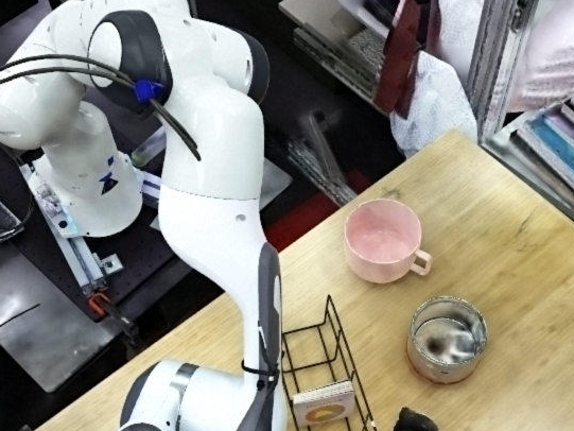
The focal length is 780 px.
**Compute the depth of the point at (323, 246) in camera coordinates.**
137 cm.

**Give me the range from the camera to the pink cup at (385, 243).**
136 cm.

**The silver metal cup at (438, 342) is how far from the camera?**
123 cm.

**Based on this photo, what's the distance between the pink cup at (385, 243) and the silver metal cup at (438, 342)?**
21 cm.

**Is the gap between the camera and the point at (422, 167) smaller than 100 cm? (Y/N)**
N.

